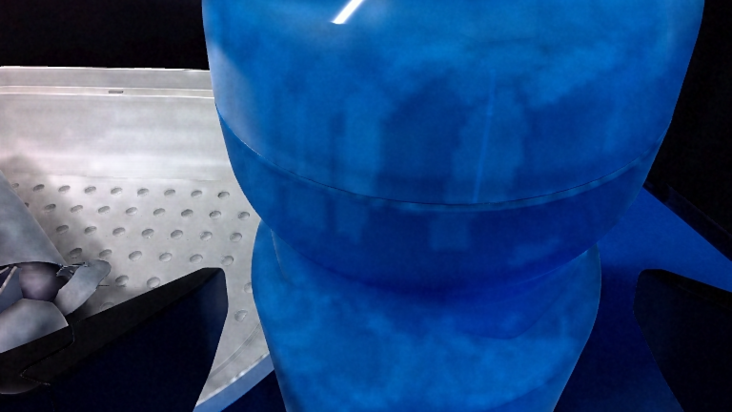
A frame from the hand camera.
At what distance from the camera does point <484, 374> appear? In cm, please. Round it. approx. 9 centimetres
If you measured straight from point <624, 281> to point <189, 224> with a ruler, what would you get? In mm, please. approx. 223 millimetres
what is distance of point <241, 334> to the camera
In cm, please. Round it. approx. 23 centimetres
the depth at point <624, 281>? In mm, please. approx. 251 millimetres
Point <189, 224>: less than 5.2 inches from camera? nope
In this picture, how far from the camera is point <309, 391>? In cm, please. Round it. approx. 10 centimetres
